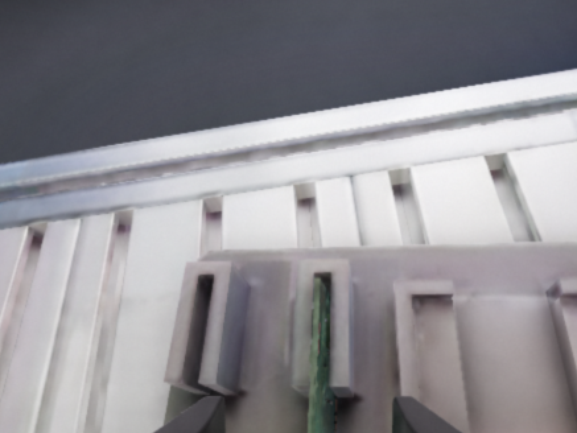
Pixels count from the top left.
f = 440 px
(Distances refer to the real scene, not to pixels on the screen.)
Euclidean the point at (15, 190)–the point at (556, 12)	1.561 meters.
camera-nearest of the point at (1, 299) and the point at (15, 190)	The point at (1, 299).
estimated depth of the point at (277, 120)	0.204 meters.
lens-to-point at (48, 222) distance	0.202 meters.
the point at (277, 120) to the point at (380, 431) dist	0.133 meters.
